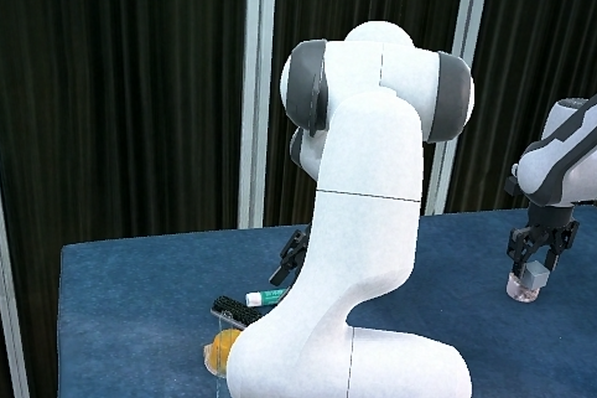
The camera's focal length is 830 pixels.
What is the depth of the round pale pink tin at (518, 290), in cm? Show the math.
Real size: about 5.8 cm
Edge pixels: (506, 287), (537, 296)
Apparent size = sqrt((537 - 506)^2 + (296 - 287)^2) = 32 px
Depth = focal length * real size / apparent size = 830 * 5.8 / 32 = 150.4 cm
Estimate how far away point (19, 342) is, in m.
1.944
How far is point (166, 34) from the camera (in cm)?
162.3
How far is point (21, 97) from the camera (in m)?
1.629
